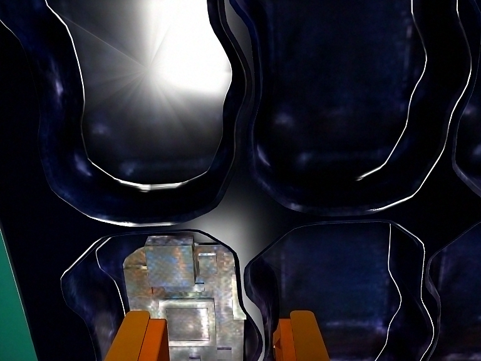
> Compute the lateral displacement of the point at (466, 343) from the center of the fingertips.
right: 8.4 centimeters
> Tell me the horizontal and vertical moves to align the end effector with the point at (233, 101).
right: 0.2 centimeters, then up: 3.2 centimeters
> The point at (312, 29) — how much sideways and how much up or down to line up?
right: 2.3 centimeters, then up: 5.0 centimeters
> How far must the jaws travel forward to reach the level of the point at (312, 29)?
6.1 centimeters
